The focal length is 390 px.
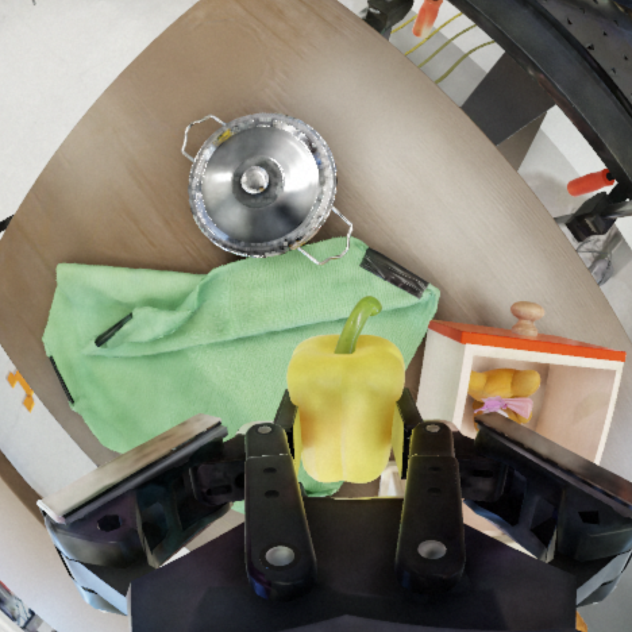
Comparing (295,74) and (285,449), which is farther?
(295,74)

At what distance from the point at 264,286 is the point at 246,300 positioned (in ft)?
0.054

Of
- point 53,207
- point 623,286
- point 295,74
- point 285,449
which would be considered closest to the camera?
point 285,449

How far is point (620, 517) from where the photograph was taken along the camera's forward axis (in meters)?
0.055

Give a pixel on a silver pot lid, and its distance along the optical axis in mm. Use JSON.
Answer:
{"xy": [255, 185], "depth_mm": 232}

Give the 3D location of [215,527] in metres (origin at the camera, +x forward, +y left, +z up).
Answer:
(0.320, 0.097, -0.198)

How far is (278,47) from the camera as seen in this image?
0.254 m

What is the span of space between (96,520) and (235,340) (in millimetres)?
222

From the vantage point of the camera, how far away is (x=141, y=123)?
27.0 cm

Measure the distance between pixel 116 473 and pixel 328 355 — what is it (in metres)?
0.084

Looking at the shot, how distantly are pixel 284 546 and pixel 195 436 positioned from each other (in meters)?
0.050

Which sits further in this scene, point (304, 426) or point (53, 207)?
point (53, 207)

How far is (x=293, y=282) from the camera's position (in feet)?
0.896

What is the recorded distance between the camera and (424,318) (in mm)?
269

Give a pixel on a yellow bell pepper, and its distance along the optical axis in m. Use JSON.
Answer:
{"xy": [332, 380], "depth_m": 0.132}

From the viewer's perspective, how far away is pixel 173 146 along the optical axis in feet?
0.891

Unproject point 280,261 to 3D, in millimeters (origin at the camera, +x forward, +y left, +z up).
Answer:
(271, 25, 39)

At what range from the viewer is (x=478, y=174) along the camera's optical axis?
25.9 cm

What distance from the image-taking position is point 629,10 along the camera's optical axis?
177mm
